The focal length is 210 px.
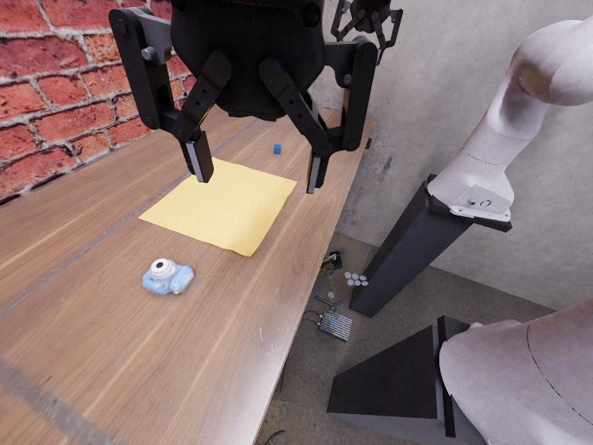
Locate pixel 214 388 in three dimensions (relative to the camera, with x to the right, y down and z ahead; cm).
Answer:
(-12.1, 24.3, 30.6)

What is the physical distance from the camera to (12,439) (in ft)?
0.848

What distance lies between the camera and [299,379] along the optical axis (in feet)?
3.351

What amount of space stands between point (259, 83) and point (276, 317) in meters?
0.361

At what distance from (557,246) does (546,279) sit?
28.8cm

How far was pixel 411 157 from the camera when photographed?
3.602ft

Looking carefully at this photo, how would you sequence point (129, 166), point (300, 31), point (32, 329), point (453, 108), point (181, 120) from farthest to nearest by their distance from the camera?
1. point (453, 108)
2. point (129, 166)
3. point (32, 329)
4. point (181, 120)
5. point (300, 31)

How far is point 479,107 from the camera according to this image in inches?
34.16

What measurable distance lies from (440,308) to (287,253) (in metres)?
1.344

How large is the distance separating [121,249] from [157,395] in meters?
0.295

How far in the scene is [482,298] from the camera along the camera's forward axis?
138.9cm

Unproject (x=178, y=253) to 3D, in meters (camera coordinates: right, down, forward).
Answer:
(-0.253, 0.067, 0.449)

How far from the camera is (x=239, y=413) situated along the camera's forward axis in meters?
0.290

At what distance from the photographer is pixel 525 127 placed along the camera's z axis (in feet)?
1.471

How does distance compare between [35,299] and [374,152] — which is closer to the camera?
[35,299]

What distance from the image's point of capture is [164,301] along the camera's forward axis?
38.1 centimetres

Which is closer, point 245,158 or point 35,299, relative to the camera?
point 35,299
